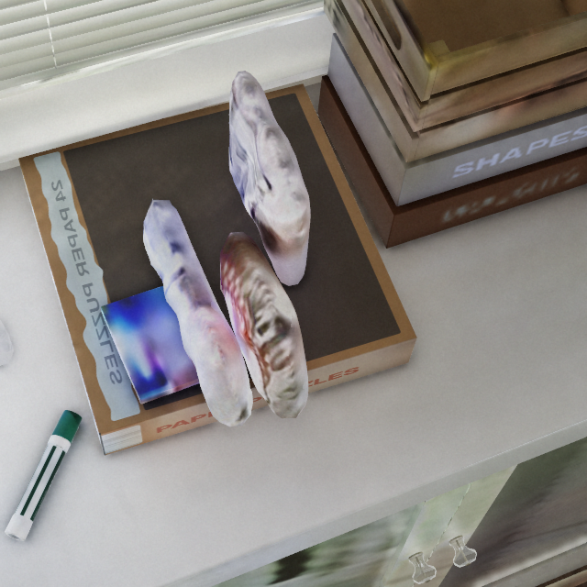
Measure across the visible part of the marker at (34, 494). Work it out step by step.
Physical span ≈ 9.4 cm
Edges: (13, 538), (62, 437)
Span in the image = √((62 - 13)² + (538 - 437)²) = 112 px
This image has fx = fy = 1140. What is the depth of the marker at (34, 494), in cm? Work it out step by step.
Depth = focal length × physical span / span in the image = 1140 × 9.4 / 112 = 95.7 cm
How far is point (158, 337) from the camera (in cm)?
98.7
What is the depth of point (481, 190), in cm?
109.0
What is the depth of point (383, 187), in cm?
108.0
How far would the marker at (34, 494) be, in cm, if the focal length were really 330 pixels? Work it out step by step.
Depth = focal length × physical span / span in the image = 330 × 9.4 / 112 = 27.7 cm
